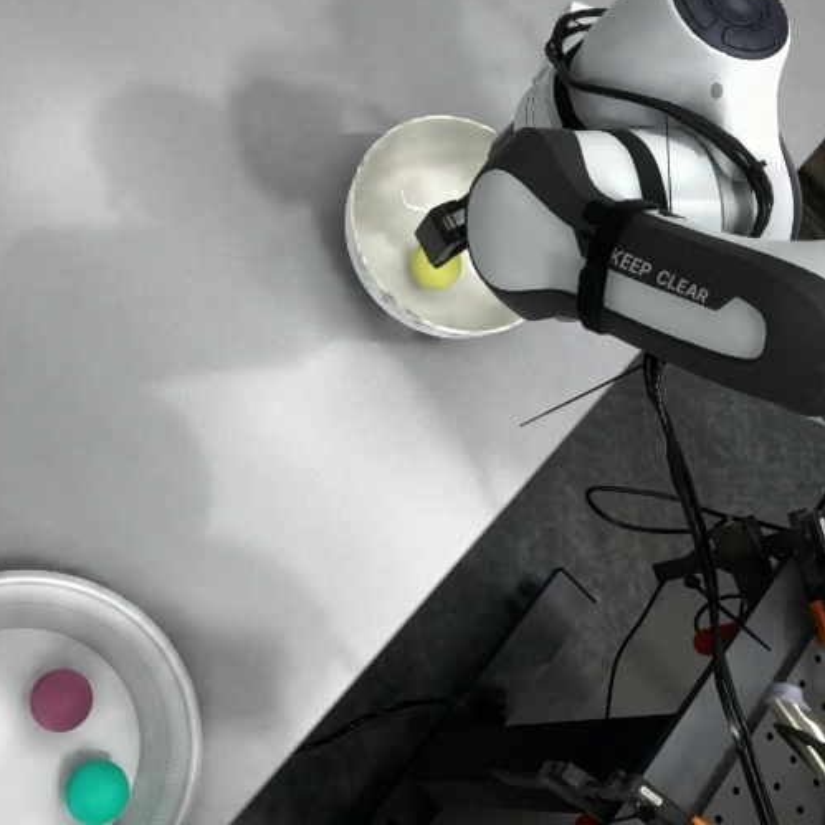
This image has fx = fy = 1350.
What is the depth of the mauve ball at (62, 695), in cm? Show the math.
True size ≈ 3.9 cm
Edges: (46, 729), (75, 671)
Apparent size = √((75 - 46)² + (729 - 671)²) = 65 px
Depth = focal length · true size / apparent size = 1350 · 3.9 / 65 = 81.0 cm
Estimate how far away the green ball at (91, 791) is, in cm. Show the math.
True size ≈ 3.9 cm
Edges: (64, 791), (128, 791)
Apparent size = 128 - 64 = 64 px
Depth = focal length · true size / apparent size = 1350 · 3.9 / 64 = 82.3 cm
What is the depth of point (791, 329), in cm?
54.4
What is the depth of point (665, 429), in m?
0.66
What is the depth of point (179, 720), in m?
0.89
